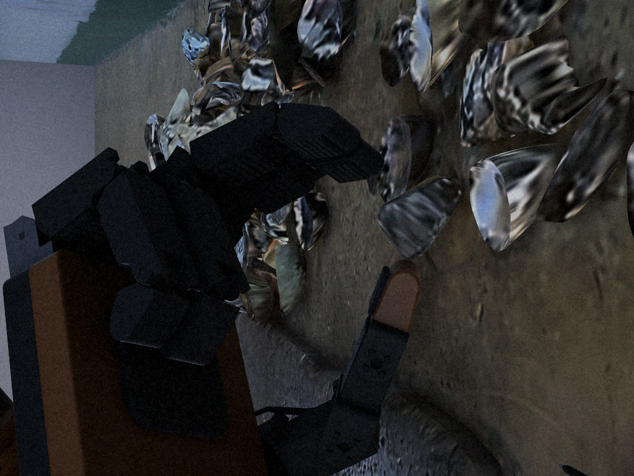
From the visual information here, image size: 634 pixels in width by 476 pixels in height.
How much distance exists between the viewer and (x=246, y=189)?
0.46 metres

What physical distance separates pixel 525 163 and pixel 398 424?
18.8cm

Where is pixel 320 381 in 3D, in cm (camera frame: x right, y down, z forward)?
(0.2, 9.8, 61.4)

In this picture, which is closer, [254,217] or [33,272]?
[33,272]

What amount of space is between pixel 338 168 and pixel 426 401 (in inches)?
5.47

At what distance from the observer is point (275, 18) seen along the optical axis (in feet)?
2.02

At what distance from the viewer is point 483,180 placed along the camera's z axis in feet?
1.30

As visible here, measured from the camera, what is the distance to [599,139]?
32.5 cm

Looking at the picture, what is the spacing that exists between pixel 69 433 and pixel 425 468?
0.19 m

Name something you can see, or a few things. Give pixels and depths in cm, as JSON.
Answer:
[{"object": "grey shell", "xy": [419, 210], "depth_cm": 43.6}, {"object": "oyster shell", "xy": [579, 172], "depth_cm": 33.2}]

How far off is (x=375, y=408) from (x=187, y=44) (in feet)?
1.70

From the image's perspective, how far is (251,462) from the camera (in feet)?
1.41

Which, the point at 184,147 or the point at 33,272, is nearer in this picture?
the point at 33,272

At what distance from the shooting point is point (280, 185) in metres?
0.45

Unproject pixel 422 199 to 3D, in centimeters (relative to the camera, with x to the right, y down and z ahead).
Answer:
(5.1, -1.9, 43.8)

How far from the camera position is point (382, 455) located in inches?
19.72

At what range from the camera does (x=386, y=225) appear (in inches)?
17.37

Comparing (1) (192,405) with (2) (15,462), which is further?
(2) (15,462)
